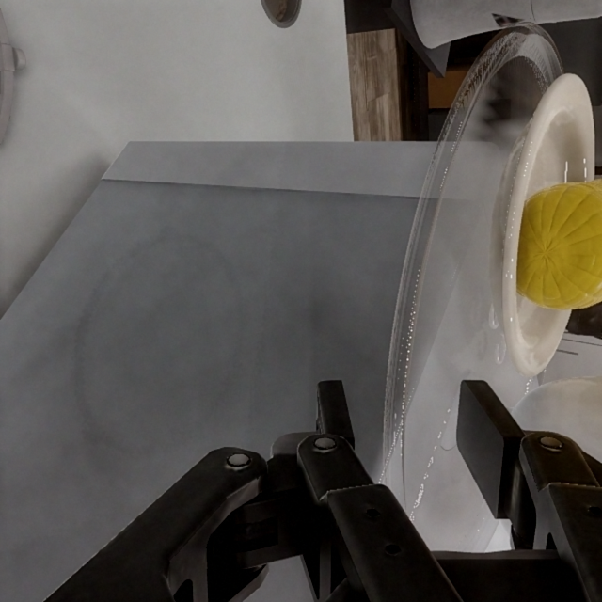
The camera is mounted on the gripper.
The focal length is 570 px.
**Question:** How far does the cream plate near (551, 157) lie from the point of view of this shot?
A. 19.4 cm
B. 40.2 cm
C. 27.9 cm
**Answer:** C

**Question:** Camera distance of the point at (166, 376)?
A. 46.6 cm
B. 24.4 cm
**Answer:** B

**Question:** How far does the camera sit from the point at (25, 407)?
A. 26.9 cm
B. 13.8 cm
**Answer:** A

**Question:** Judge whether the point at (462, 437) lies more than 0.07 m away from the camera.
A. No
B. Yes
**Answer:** B

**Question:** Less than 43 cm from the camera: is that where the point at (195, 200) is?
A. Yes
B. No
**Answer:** A

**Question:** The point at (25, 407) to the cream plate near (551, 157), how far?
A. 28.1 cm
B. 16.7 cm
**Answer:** A

